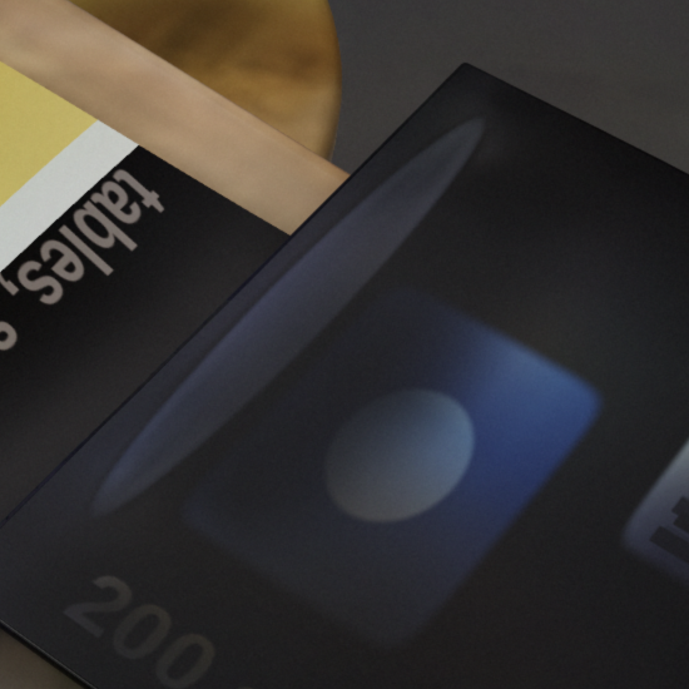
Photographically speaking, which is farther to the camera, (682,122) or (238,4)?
(682,122)

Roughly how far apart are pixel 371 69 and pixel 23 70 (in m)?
1.442

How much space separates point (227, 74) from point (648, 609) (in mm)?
640

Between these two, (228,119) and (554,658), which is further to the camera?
(228,119)

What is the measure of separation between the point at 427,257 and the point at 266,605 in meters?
0.089

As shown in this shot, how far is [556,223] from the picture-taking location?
1.887 ft

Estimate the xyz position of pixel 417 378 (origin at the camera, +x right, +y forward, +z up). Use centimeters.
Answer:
(1.4, 54.8, -0.7)

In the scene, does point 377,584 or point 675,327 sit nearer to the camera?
point 377,584

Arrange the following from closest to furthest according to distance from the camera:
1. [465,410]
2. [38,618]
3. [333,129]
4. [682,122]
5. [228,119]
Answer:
[38,618] < [465,410] < [228,119] < [333,129] < [682,122]

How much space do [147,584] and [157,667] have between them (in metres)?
0.017

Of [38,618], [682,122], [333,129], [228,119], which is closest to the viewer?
[38,618]

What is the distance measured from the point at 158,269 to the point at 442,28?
5.032 feet

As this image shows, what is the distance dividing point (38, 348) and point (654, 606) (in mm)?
154

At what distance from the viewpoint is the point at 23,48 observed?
672 mm

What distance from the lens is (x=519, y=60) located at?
2.121 metres

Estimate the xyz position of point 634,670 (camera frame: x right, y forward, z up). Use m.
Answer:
(0.051, 0.510, -0.058)

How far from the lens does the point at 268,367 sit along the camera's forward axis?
0.547 metres

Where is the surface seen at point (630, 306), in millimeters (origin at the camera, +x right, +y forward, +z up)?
(56, 563, 7)

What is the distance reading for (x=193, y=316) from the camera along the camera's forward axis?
0.613 meters

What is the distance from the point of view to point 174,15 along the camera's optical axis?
1.149m

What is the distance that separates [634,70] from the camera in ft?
6.975

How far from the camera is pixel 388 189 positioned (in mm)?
577

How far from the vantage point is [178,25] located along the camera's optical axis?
1145mm
